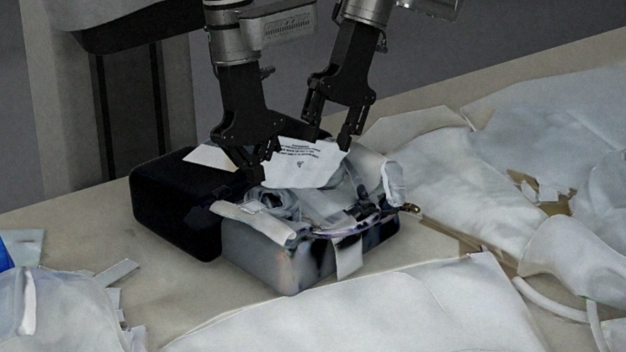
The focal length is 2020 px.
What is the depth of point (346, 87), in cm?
238.0
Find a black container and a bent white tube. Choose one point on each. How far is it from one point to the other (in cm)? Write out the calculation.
Black container: pixel (179, 189), depth ≈ 239.4 cm
Bent white tube: pixel (538, 296), depth ≈ 230.6 cm
Difference in the image plane ≈ 42.7 cm
Depth difference = 239.4 − 230.6 = 8.8 cm
Total distance = √(difference in the image plane² + depth difference²) = √(42.7² + 8.8²) = 43.6 cm
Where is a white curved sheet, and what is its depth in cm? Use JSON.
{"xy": [579, 256], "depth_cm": 229.0}
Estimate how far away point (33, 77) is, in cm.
280.1
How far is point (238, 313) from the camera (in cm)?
232.8
